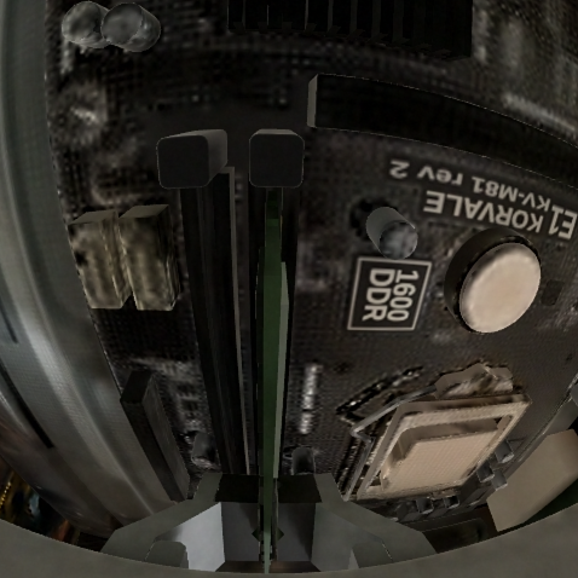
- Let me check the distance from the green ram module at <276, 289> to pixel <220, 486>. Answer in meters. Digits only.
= 0.063
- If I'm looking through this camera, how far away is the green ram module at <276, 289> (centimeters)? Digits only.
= 2.4
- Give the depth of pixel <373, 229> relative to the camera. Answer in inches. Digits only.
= 1.9
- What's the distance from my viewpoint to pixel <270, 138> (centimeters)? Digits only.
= 3.0
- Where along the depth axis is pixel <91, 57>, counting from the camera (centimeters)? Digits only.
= 3.6
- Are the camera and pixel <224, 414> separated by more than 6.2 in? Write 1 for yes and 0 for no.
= 0
